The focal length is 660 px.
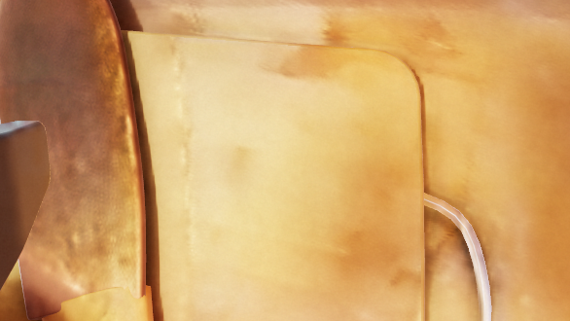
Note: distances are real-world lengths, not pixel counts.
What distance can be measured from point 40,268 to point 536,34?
291 millimetres

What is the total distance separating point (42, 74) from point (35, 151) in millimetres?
239

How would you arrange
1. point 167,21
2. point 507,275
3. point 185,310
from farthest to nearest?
1. point 167,21
2. point 507,275
3. point 185,310

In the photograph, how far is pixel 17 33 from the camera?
330 mm

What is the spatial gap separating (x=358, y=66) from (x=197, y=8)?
0.329 ft

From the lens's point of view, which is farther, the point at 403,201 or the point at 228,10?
the point at 228,10

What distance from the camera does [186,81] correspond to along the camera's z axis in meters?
0.346

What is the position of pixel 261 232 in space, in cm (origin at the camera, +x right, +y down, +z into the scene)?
(-1.2, 3.5, 32.9)

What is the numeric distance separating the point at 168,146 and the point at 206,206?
1.46 inches

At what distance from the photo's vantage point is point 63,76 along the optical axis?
322 mm

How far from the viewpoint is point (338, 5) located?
1.238 feet

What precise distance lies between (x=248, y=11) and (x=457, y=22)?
12.0 cm

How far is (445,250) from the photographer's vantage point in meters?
0.346

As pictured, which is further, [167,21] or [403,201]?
[167,21]

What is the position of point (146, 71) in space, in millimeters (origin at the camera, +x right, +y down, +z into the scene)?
(-73, -47, 346)

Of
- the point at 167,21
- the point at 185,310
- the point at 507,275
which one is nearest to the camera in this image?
the point at 185,310

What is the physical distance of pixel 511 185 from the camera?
1.165ft

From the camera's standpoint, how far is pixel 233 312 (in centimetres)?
32.0

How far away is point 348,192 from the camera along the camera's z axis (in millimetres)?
335

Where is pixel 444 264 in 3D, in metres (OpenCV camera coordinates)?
(0.081, 0.053, 0.345)

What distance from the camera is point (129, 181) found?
1.032 feet

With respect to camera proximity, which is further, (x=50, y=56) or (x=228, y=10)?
(x=228, y=10)

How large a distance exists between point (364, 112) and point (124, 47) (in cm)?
13.2
